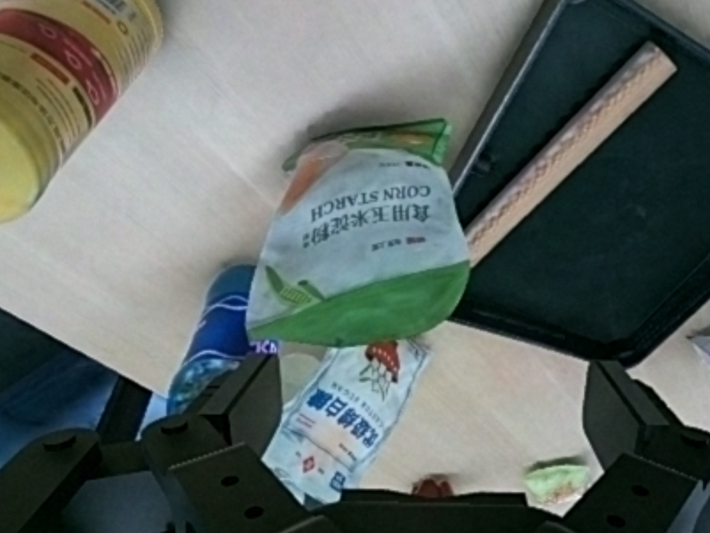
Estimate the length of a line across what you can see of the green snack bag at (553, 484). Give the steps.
Physical size ≈ 8.0 cm
Edges: (532, 490), (587, 477)
Size in pixels = sqrt((587 - 532)^2 + (490 - 477)^2) = 57 px
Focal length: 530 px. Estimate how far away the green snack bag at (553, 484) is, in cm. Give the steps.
Distance = focal length * physical size / size in pixels = 530 * 8.0 / 57 = 74.4 cm
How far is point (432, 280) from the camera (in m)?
0.285
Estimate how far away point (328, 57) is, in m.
0.360
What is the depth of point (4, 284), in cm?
46.2
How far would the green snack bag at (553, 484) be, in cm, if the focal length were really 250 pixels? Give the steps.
Distance = focal length * physical size / size in pixels = 250 * 8.0 / 57 = 35.1 cm
